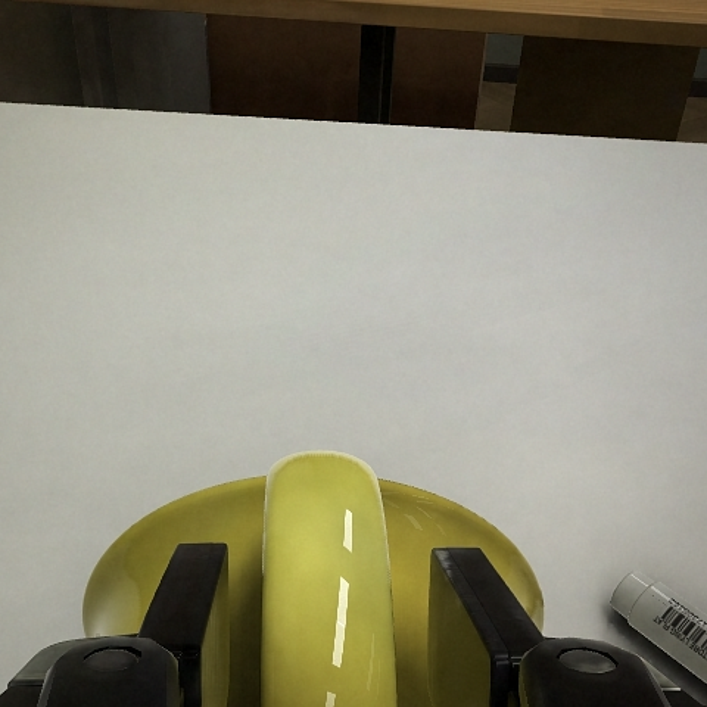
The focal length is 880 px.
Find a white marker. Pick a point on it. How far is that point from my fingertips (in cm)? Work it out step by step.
Where the fingertips would meet: at (328, 611), depth ≈ 12.6 cm
White marker: at (653, 609), depth ≈ 23.6 cm
Ahead = object depth - fingertip depth = 23.6 - 12.6 = 11.0 cm
Right of the fingertips ≈ 9.1 cm
Down from the fingertips ≈ 3.2 cm
Straight-line distance = √(ahead² + right² + down²) = √(11.0² + 9.1² + 3.2²) = 14.6 cm
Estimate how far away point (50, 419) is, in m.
0.32
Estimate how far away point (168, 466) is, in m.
0.30
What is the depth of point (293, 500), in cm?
11.3
